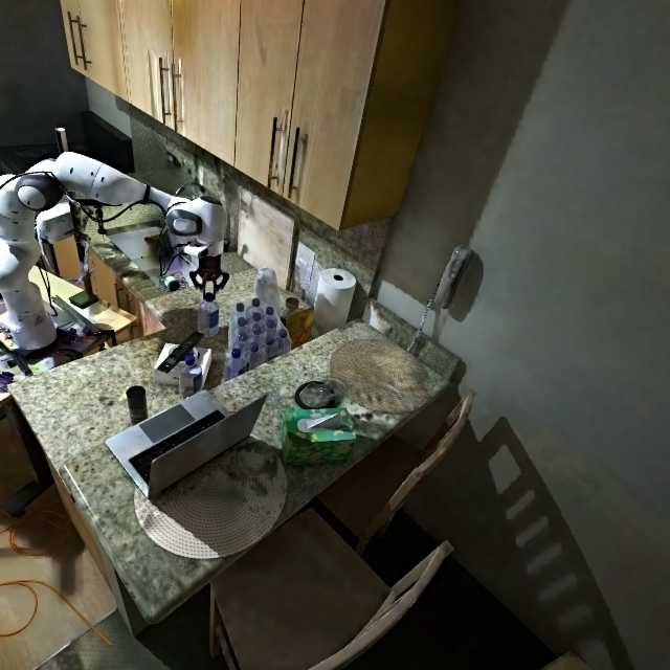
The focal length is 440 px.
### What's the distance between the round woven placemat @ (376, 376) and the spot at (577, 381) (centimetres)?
About 64 cm

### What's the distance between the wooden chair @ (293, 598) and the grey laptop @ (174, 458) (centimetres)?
About 59 cm

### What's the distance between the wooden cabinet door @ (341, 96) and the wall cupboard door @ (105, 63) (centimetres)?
About 150 cm

